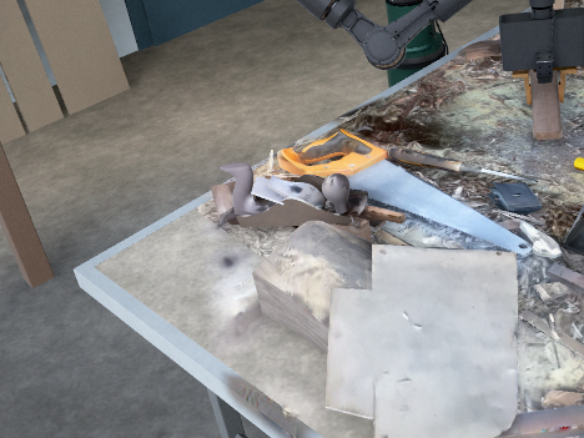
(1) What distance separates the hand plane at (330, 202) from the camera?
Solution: 137 cm
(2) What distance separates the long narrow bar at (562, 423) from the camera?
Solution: 100 cm
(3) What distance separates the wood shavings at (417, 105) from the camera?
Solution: 171 cm
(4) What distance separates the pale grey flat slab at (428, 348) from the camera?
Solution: 108 cm
